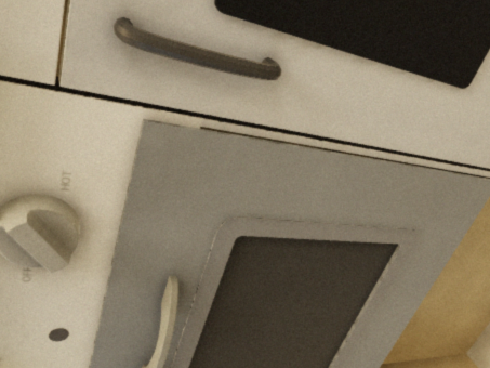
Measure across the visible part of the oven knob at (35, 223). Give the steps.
Physical size: about 4.5 cm
Edge pixels: (27, 267), (42, 194)
Size in pixels = sqrt((42 - 27)^2 + (267 - 194)^2) = 75 px
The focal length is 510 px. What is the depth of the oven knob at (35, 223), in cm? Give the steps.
Distance from the camera = focal length * physical size / size in pixels = 510 * 4.5 / 75 = 30.6 cm
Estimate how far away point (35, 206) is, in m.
0.277
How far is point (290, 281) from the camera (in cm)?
42.4
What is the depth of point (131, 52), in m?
0.259
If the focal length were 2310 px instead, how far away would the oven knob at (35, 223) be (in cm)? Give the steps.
Distance from the camera = focal length * physical size / size in pixels = 2310 * 4.5 / 75 = 138.6 cm
